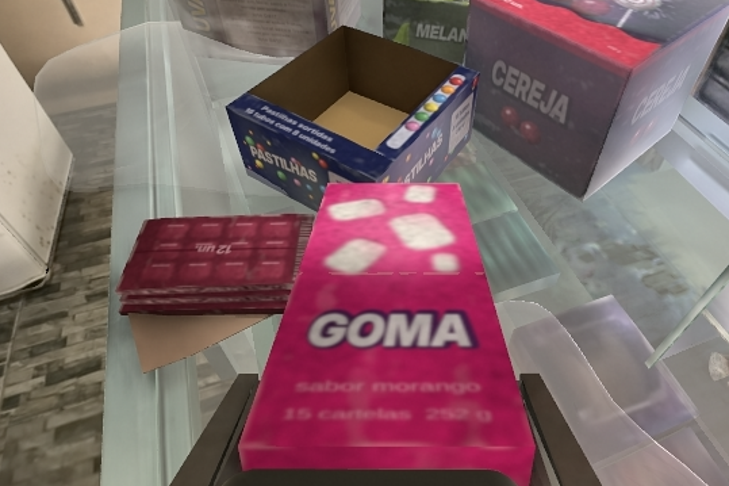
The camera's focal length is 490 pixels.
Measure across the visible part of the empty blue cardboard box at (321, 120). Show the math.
Actual size ≈ 16.5 cm
Endpoints: (236, 142), (478, 80)
Size in pixels = √((478 - 236)² + (142 - 80)²) = 250 px
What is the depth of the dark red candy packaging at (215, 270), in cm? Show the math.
Actual size ≈ 5.8 cm
Endpoints: (215, 216), (215, 315)
Size in pixels = 315 - 216 = 99 px
Depth = focal length · actual size / size in pixels = 490 · 5.8 / 99 = 28.7 cm
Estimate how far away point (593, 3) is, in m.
0.302
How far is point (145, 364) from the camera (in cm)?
24.6
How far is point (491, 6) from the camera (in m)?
0.306
